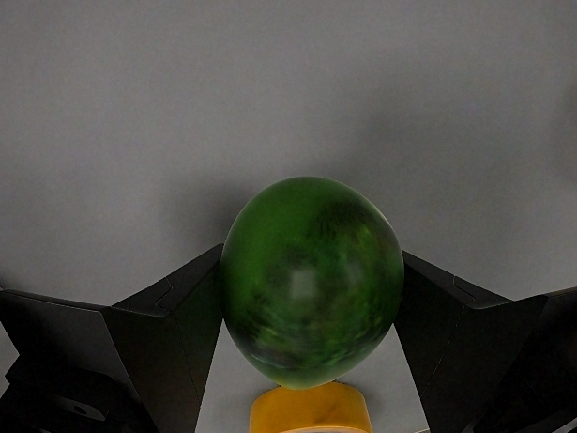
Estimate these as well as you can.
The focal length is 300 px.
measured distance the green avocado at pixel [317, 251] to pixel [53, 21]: 17.4 cm
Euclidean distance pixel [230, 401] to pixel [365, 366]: 10.9 cm
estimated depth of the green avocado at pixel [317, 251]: 6.7 cm
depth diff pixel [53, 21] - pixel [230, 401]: -10.5 cm
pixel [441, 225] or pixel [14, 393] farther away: Pixel [441, 225]
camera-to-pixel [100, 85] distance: 11.9 cm
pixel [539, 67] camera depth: 11.9 cm
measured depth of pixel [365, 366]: 19.5 cm
